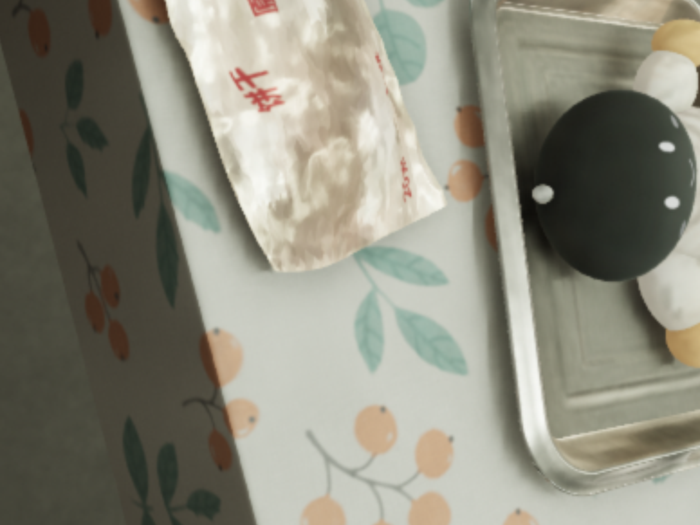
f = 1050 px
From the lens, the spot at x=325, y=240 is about 16.3 in away.
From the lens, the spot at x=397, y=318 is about 17.8 in away.
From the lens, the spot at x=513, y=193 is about 18.6 in away.
